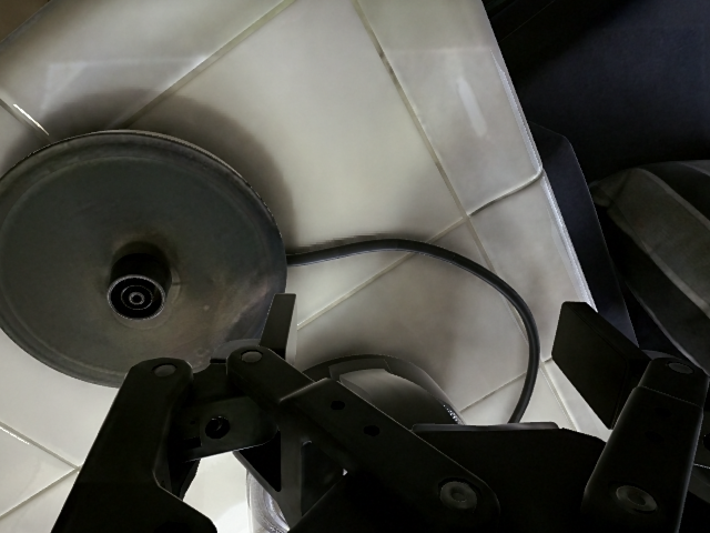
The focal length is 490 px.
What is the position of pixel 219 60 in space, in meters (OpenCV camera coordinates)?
(-0.063, -0.096, 0.224)

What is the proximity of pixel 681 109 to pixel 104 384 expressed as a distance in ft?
3.356

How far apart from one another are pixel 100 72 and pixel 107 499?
20.1 cm

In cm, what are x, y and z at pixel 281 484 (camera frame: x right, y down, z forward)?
(-1.6, 4.6, 10.2)

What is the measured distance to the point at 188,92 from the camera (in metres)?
0.227

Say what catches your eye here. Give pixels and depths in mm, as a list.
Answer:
- black power cord (458, 258): 299 mm

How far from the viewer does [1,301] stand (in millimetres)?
232

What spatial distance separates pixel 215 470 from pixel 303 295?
163mm

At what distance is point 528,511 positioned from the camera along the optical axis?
3.13 inches

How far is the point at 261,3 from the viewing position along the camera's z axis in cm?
21.7

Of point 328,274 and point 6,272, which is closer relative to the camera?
point 6,272

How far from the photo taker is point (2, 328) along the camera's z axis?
239 millimetres

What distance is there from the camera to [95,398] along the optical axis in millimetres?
300

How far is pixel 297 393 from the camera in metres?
0.094

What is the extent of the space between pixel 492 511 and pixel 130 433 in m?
0.062

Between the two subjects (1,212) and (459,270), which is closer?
(1,212)

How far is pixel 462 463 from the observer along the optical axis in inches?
3.50

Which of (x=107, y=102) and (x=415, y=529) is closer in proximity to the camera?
(x=415, y=529)
